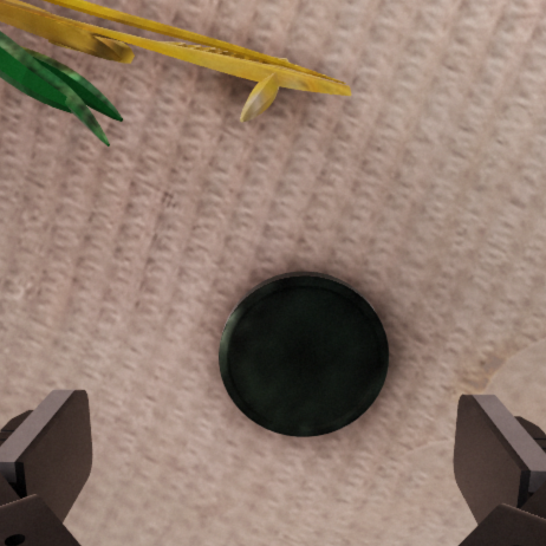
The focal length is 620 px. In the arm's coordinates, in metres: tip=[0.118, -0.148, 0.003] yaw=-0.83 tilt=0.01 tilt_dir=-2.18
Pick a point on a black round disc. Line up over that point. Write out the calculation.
Black round disc: at (300, 376)
Where the gripper would land: (273, 339)
Error right in the picture ≈ 0.009 m
Error up in the picture ≈ -0.014 m
Picture right, in the arm's axes = (cos(yaw), sin(yaw)) = (cos(-0.83), sin(-0.83)) = (0.675, -0.738)
Picture up, in the arm's axes = (-sin(yaw), cos(yaw)) = (0.738, 0.675)
Move = error right * picture right + error up * picture up = 0.009 * (0.675, -0.738) + (-0.014) * (0.738, 0.675) = (-0.004, -0.016) m
Goal = tip + move = (0.118, -0.148) + (-0.004, -0.016) = (0.114, -0.164) m
Length of the move = sqrt((-0.004)^2 + (-0.016)^2) = 0.016 m
Lined up before moving (within 0.02 m)? 0.016 < 0.02, so yes
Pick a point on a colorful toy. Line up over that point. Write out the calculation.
Colorful toy: at (233, 60)
Where the gripper would land: (273, 339)
Error right in the picture ≈ -0.011 m
Error up in the picture ≈ 0.086 m
Picture right, in the arm's axes = (cos(yaw), sin(yaw)) = (cos(-0.83), sin(-0.83)) = (0.675, -0.738)
Picture up, in the arm's axes = (-sin(yaw), cos(yaw)) = (0.738, 0.675)
Move = error right * picture right + error up * picture up = -0.011 * (0.675, -0.738) + 0.086 * (0.738, 0.675) = (0.056, 0.066) m
Goal = tip + move = (0.118, -0.148) + (0.056, 0.066) = (0.174, -0.082) m
Length of the move = sqrt(0.056^2 + 0.066^2) = 0.087 m
Lined up before moving (within 0.02 m)? 0.087 >= 0.02, so no
